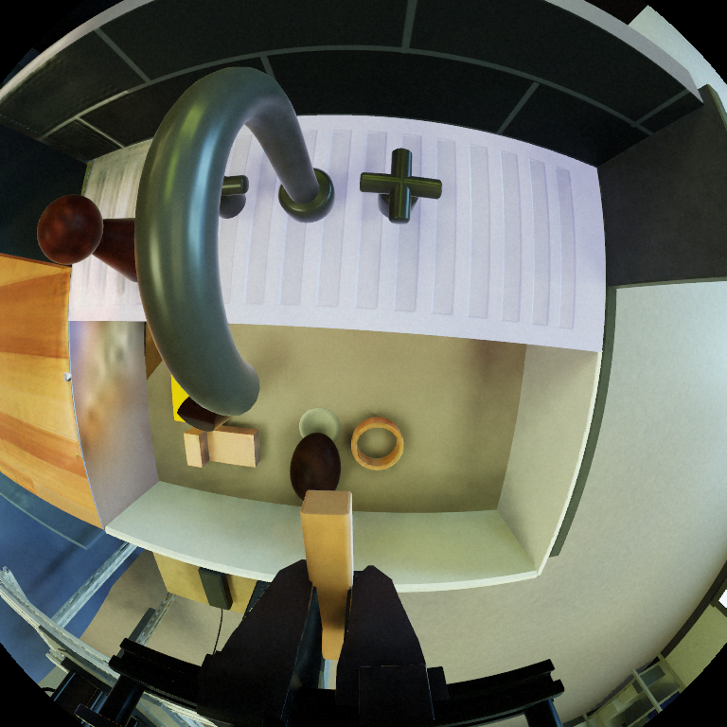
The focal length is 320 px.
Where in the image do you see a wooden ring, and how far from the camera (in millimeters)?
(379, 423), 232 millimeters

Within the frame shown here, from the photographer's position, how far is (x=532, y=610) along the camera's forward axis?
2.672 feet

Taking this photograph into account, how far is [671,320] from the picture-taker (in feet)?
2.20

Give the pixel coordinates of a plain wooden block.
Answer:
[225,451]

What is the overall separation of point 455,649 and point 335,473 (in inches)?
50.15

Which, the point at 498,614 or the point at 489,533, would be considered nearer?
the point at 489,533

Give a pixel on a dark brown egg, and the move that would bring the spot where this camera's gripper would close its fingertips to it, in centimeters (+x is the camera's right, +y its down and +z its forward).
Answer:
(310,457), offset (-2.9, 0.1, 13.7)

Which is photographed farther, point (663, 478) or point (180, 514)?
point (663, 478)

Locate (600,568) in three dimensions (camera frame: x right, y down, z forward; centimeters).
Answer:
(92.3, 79.7, 79.6)

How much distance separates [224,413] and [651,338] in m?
1.10

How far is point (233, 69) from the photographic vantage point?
37 millimetres

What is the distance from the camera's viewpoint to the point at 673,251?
0.09 m

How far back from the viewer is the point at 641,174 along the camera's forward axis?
0.322 ft

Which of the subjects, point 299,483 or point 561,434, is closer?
point 561,434

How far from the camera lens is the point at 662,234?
94mm

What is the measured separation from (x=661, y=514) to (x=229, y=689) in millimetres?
1551

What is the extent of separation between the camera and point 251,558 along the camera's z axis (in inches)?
7.20

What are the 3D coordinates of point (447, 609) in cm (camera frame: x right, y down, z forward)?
(27.8, 81.4, 80.0)

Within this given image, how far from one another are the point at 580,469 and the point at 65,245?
287mm

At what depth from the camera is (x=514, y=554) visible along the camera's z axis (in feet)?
0.63
